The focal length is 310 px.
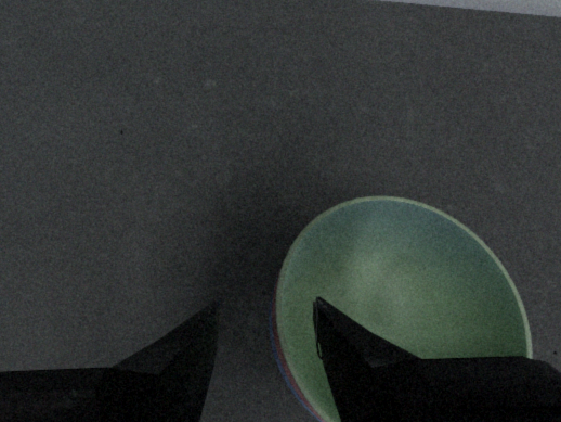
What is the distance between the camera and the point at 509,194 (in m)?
0.370

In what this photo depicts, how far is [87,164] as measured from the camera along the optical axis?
1.048ft

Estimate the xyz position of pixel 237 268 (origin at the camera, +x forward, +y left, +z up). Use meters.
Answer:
(0.287, 0.041, -0.056)

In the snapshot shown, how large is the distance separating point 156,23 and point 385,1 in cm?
34.6

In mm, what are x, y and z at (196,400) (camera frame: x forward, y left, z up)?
(93, 27, -62)

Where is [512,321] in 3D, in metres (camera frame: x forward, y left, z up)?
(0.182, -0.138, -0.067)

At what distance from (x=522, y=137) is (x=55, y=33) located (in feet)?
1.989

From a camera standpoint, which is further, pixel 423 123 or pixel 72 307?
pixel 423 123

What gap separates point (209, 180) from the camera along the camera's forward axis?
329mm

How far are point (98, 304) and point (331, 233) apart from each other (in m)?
0.209

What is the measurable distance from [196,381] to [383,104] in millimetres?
403

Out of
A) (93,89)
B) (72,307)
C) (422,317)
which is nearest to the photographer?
(422,317)

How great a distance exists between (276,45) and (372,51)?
0.134 m

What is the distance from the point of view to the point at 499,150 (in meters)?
0.401

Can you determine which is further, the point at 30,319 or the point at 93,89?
the point at 93,89

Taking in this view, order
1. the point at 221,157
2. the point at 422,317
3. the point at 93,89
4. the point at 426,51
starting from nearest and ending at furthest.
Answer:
the point at 422,317 → the point at 221,157 → the point at 93,89 → the point at 426,51

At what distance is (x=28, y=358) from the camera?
0.230 metres

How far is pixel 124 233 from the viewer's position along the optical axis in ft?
0.949

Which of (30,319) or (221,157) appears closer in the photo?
(30,319)

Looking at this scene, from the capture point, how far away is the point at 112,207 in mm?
300

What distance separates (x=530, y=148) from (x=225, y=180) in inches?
15.16

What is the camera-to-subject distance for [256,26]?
1.488 ft

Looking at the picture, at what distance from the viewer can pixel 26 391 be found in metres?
0.048
